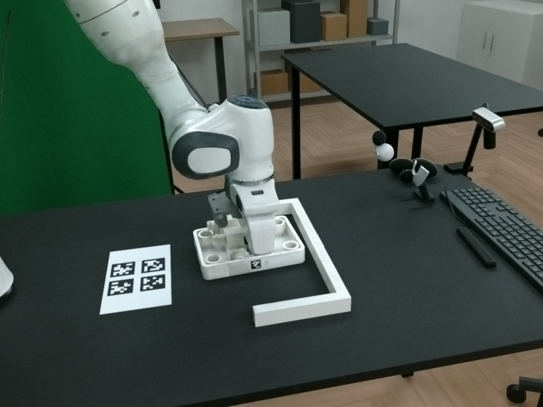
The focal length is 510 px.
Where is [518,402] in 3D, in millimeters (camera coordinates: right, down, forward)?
(767, 618, 1604)

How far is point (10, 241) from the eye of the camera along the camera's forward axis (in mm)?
1154

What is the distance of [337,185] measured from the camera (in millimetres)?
1352

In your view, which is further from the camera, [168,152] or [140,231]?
[168,152]

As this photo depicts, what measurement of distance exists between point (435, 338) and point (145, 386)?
1.521 feet

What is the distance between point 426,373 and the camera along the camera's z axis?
1730mm

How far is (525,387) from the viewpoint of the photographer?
1561 millimetres

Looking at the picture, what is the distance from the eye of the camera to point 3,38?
162.9cm

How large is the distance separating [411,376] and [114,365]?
1.203 m

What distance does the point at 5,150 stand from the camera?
173.7 cm

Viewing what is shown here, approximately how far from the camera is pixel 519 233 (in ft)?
3.523

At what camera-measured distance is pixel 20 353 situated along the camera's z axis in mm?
837

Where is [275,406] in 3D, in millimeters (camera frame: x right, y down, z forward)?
(13, 645, 1628)

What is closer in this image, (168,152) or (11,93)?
(11,93)

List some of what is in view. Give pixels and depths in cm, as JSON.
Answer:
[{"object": "keyboard", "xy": [494, 228], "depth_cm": 109.6}, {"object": "white desk leg", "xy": [231, 241], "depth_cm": 102.5}, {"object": "long black bar", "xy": [480, 254], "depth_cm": 102.0}]

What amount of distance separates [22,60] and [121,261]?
996mm

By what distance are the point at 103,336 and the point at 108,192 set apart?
1.297 m

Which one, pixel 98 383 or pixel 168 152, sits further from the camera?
pixel 168 152
